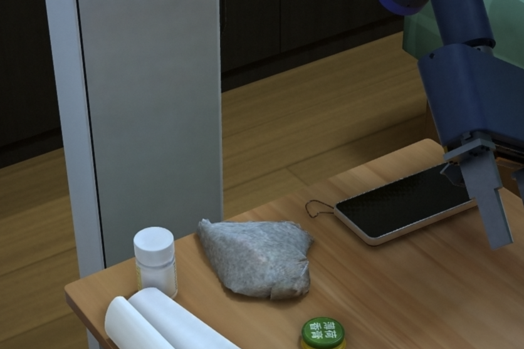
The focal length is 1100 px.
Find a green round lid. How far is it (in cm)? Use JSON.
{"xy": [319, 338], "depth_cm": 101.0}
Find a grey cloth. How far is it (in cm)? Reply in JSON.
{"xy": [271, 262], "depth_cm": 107.3}
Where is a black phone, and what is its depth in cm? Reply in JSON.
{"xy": [373, 220], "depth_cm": 114.8}
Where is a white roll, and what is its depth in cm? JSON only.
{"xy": [120, 319], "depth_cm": 100.4}
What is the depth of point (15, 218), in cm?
246.2
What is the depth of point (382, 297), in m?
1.070
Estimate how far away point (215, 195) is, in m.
1.372
